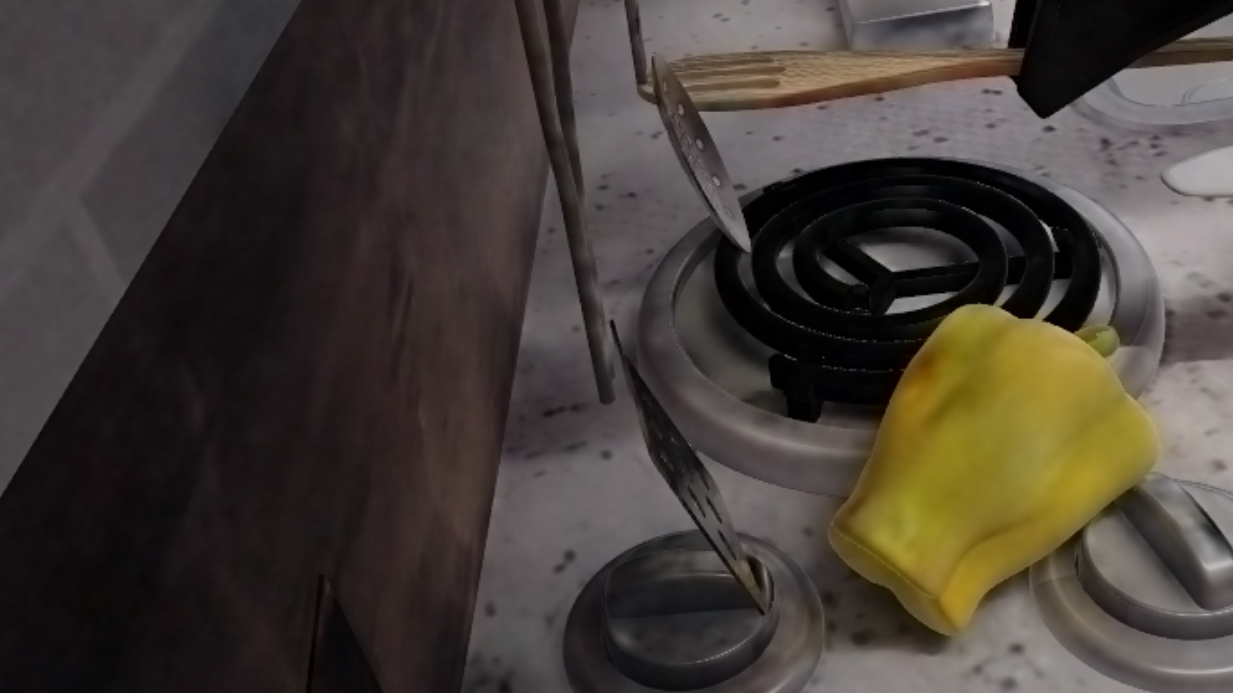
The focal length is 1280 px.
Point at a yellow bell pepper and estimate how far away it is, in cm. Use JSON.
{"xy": [972, 499], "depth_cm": 23.6}
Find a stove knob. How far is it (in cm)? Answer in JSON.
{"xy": [1172, 537], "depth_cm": 24.0}
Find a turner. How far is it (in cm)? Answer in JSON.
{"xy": [571, 197], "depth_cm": 15.7}
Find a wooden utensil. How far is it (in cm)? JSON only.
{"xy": [785, 69], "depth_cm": 32.7}
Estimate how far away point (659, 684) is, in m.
0.250
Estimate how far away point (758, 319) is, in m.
0.318
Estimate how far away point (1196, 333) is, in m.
0.315
